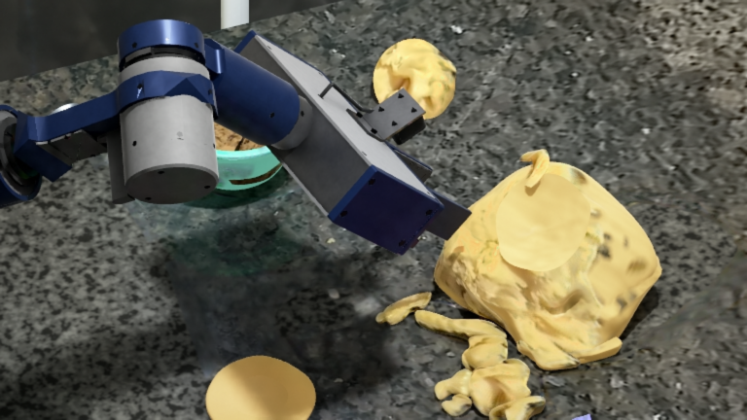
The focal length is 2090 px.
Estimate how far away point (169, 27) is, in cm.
120.5
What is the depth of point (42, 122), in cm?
122.3
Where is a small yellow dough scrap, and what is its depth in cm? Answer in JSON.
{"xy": [423, 299], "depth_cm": 150.6}
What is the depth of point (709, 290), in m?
1.536
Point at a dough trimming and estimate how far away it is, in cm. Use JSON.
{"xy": [439, 321], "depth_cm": 148.5}
